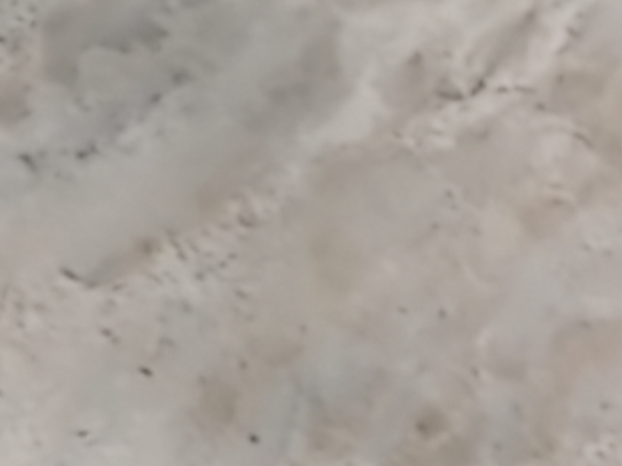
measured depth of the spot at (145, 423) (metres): 0.163
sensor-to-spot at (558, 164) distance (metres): 0.167
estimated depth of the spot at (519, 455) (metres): 0.161
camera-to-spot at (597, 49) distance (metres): 0.169
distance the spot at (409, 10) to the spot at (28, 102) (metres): 0.057
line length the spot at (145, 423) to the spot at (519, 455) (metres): 0.053
